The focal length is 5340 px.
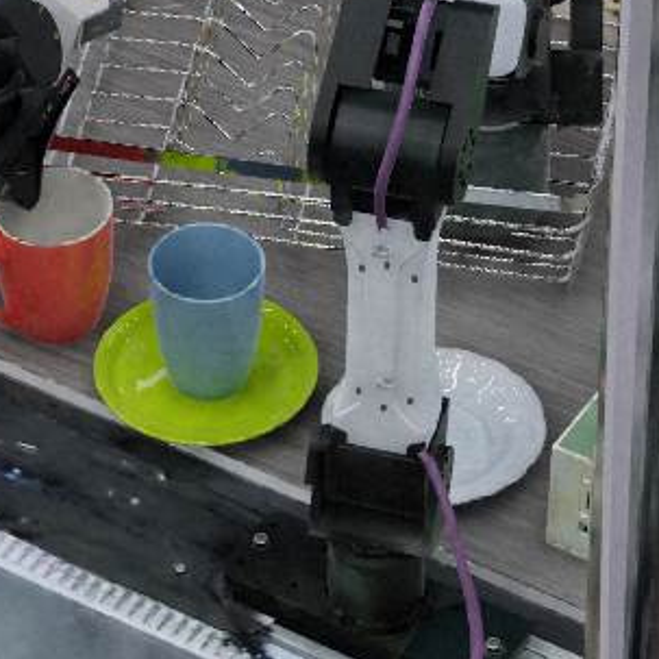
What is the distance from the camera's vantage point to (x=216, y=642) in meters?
3.454

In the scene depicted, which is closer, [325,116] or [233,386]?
[325,116]

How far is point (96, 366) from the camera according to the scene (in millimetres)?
3610

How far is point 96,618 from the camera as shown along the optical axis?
3466mm

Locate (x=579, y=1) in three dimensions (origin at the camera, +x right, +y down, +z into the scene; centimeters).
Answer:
(16.9, -22.2, 361.9)

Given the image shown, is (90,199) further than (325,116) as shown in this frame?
Yes

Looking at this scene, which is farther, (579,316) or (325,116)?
(579,316)

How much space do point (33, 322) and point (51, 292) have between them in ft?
0.124

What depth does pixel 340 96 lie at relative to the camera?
126.29 inches

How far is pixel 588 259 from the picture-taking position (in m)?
3.717

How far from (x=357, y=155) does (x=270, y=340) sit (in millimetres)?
473

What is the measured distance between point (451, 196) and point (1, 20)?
1.251ft

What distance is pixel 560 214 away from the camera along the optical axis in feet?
12.307

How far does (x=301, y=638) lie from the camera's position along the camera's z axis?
3.453 meters

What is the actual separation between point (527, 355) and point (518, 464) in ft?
0.412

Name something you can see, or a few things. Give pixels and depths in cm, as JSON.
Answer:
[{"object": "orange mug", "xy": [40, 275], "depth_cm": 359.0}, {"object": "green plate", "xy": [133, 342], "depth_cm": 363.9}, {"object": "blue cup", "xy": [201, 336], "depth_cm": 354.6}]

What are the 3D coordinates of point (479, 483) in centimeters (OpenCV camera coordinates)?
(9.9, 10.2, 354.1)

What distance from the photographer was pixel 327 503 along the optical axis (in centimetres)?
340.5
